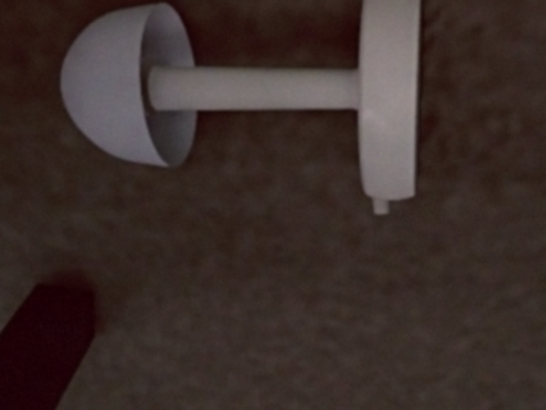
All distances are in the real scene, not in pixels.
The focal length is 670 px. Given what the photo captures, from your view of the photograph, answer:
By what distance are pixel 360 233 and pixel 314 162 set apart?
0.205ft

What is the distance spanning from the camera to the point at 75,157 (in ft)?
1.537

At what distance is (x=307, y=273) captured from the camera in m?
0.490

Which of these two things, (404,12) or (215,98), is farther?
(215,98)

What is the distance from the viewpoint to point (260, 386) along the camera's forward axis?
21.20 inches

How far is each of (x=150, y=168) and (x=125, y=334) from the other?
5.59 inches

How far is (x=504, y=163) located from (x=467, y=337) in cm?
14.4

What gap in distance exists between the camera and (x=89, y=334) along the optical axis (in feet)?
1.685

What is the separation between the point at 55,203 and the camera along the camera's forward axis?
484 millimetres

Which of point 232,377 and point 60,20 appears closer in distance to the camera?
point 60,20

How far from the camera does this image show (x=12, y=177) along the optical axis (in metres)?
0.479

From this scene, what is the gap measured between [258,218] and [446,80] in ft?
0.517

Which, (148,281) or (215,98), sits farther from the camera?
(148,281)

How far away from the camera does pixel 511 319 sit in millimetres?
491

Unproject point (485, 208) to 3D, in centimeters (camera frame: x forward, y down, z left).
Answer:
(45.5, 0.2, -14.8)

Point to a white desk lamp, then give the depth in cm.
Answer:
[136, 64], 35.2 cm

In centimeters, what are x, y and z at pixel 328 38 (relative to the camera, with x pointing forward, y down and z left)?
(41.9, -10.1, -3.5)

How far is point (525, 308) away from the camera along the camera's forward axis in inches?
19.14
